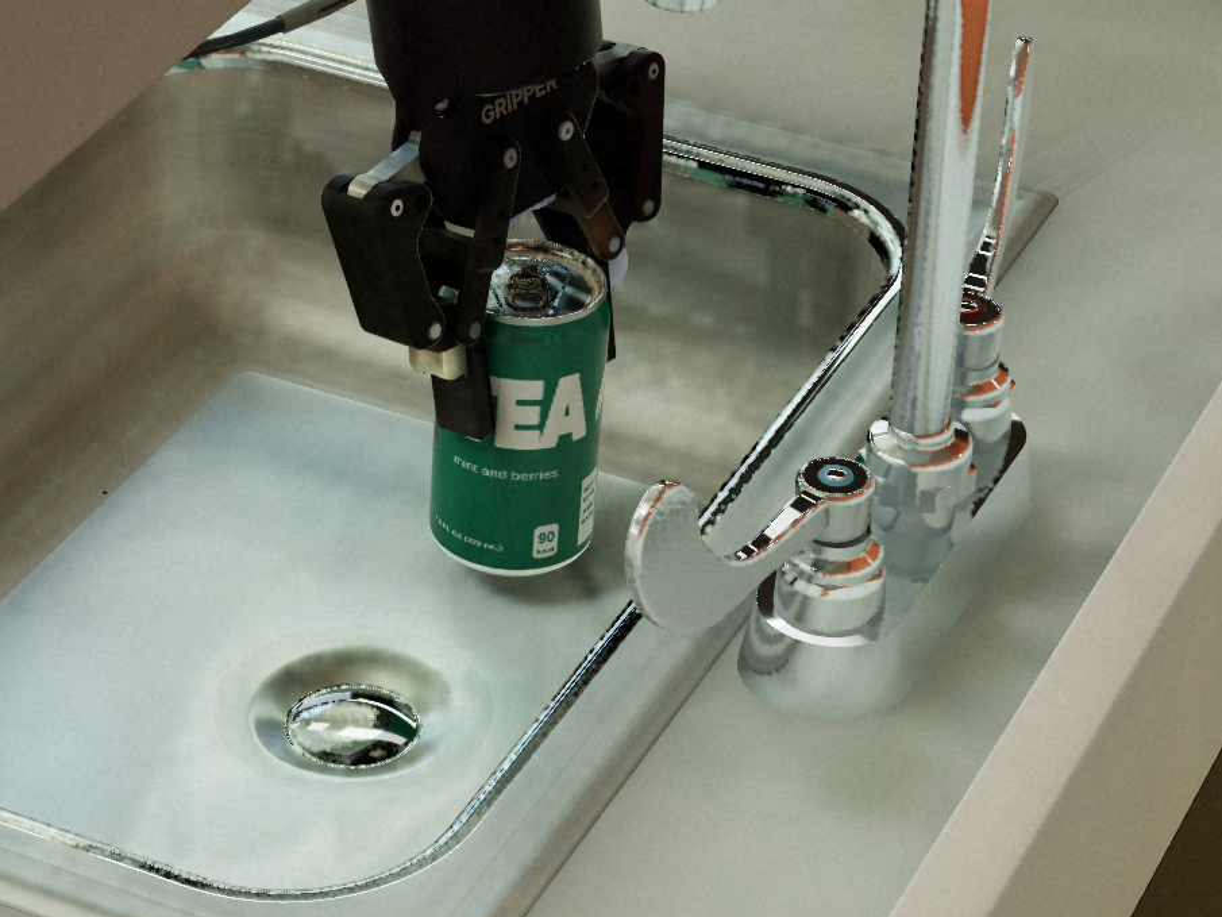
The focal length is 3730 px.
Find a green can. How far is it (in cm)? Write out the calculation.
Location: (539, 363)
Endpoints: (505, 576), (532, 239)
Span in the image = sqrt((532 - 505)^2 + (576 - 239)^2) = 338 px
True span: about 11.5 cm
Depth = focal length * true span / span in the image = 3730 * 11.5 / 338 = 126.9 cm
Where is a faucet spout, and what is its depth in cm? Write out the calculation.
Location: (929, 254)
Endpoints: (907, 213), (970, 219)
Span in the image = sqrt((970 - 907)^2 + (219 - 213)^2) = 63 px
True span: about 1.8 cm
Depth = focal length * true span / span in the image = 3730 * 1.8 / 63 = 106.6 cm
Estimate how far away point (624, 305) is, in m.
1.36
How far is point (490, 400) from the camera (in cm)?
123.0
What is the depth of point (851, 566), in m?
1.04
